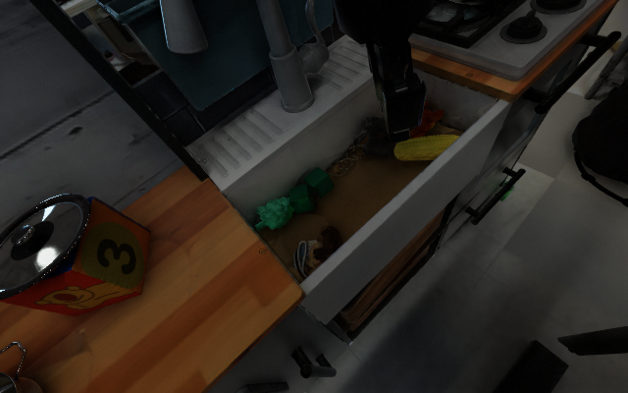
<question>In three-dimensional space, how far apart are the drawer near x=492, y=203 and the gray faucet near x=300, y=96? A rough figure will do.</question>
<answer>22 in</answer>
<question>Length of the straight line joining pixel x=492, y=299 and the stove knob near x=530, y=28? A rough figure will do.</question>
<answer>25 in</answer>
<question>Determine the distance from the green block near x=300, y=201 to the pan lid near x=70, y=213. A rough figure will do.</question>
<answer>10 in</answer>
